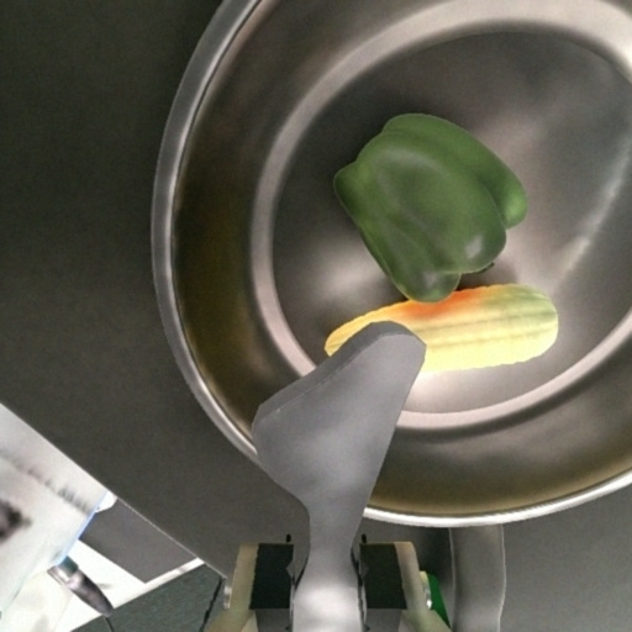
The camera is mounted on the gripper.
the dark green capsicum lateral side vs the fingertips: Right
fingertip approach offset of the dark green capsicum: 4.6 cm
the dark green capsicum vertical offset from gripper line, end-effector frame: 8.2 cm up
